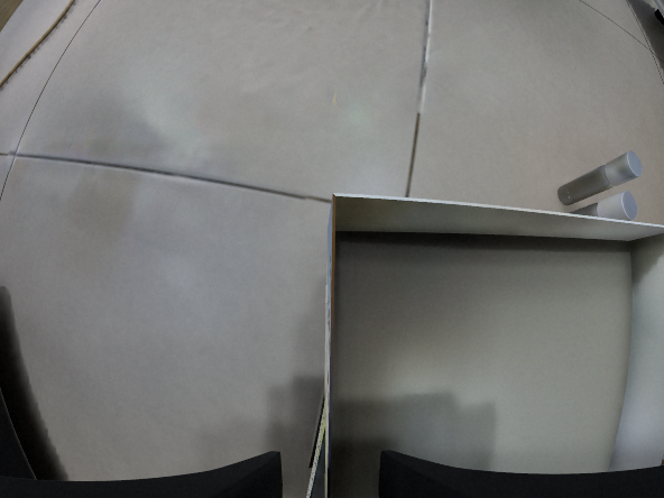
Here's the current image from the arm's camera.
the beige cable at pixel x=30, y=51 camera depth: 9.1 in
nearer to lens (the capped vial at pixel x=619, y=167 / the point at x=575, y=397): The point at x=575, y=397
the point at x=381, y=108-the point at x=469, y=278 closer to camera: The point at x=469, y=278
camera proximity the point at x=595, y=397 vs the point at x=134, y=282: The point at x=595, y=397
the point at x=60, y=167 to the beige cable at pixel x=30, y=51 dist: 9.9 in
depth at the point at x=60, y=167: 8.4 in
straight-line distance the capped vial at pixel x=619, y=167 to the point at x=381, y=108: 6.9 in
